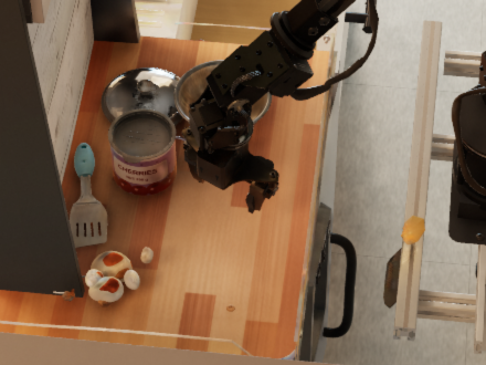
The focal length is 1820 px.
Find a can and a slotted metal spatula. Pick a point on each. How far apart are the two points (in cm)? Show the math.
Can: at (156, 171), depth ≈ 173.0 cm
Slotted metal spatula: at (86, 211), depth ≈ 172.2 cm
Gap across the image ≈ 7.6 cm
Depth gap = 173.0 - 172.2 = 0.8 cm
Total distance = √(gap across the image² + depth gap²) = √(7.6² + 0.8²) = 7.6 cm
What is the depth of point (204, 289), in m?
1.679
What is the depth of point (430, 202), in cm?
242.2
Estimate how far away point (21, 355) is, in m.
1.401
